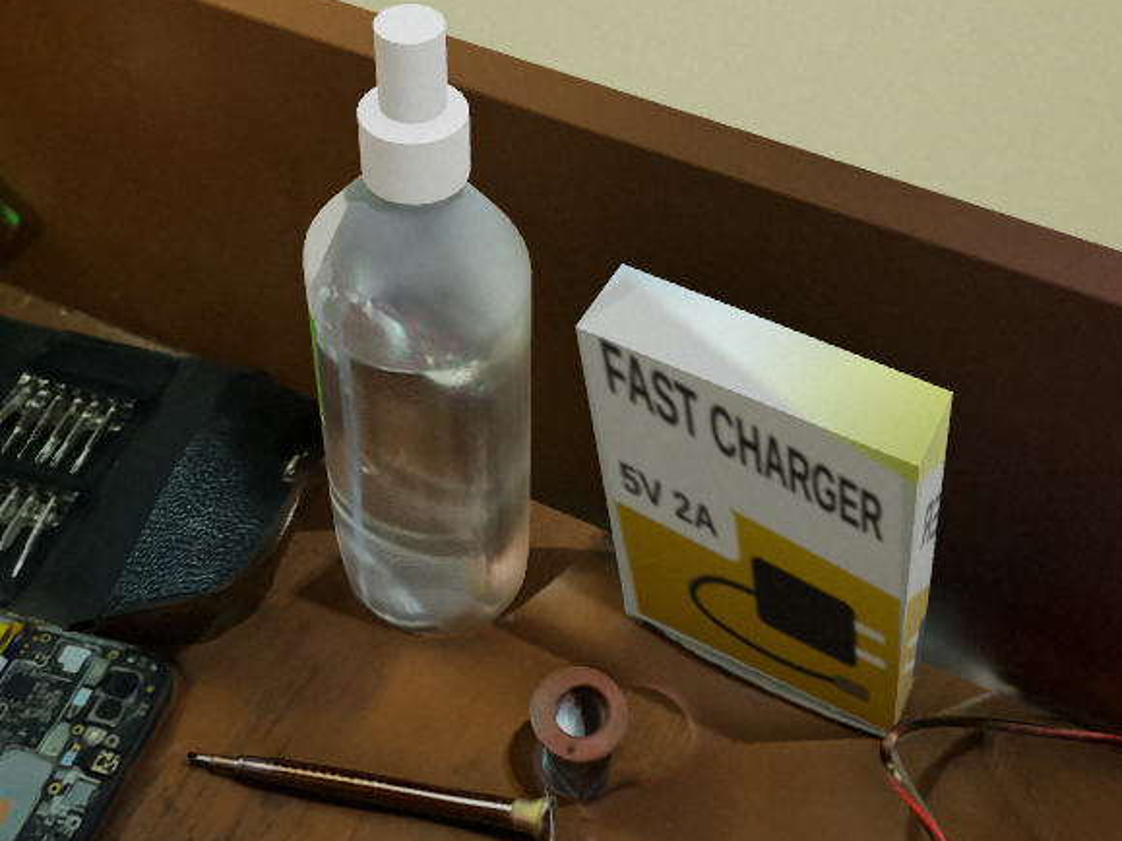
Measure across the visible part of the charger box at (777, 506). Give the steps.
True size ≈ 9.0 cm
Edges: (595, 436), (932, 567)
Size in pixels = √((932 − 595)² + (567 − 436)²) = 362 px
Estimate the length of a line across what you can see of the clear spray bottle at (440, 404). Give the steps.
True size ≈ 5.5 cm
Edges: (320, 404), (530, 404)
Size in pixels = 530 − 320 = 210 px
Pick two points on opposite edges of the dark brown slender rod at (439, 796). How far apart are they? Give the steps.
True size ≈ 8.2 cm
Edges: (252, 755), (549, 821)
Size in pixels = √((549 − 252)² + (821 − 755)²) = 304 px
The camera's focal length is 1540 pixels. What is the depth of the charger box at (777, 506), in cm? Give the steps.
Distance from the camera = focal length × true size ÷ size in pixels = 1540 × 9.0 ÷ 362 = 38.3 cm
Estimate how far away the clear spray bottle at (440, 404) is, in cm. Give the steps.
Distance from the camera = focal length × true size ÷ size in pixels = 1540 × 5.5 ÷ 210 = 40.3 cm
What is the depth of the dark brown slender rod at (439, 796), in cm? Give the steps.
Distance from the camera = focal length × true size ÷ size in pixels = 1540 × 8.2 ÷ 304 = 41.5 cm
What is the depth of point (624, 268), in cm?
37.4
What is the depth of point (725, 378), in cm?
34.8
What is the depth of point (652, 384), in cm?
36.0
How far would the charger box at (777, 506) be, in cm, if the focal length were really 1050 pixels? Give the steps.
Distance from the camera = focal length × true size ÷ size in pixels = 1050 × 9.0 ÷ 362 = 26.1 cm
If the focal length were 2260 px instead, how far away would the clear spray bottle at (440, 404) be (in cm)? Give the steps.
Distance from the camera = focal length × true size ÷ size in pixels = 2260 × 5.5 ÷ 210 = 59.2 cm
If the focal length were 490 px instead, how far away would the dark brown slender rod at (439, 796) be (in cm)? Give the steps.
Distance from the camera = focal length × true size ÷ size in pixels = 490 × 8.2 ÷ 304 = 13.2 cm
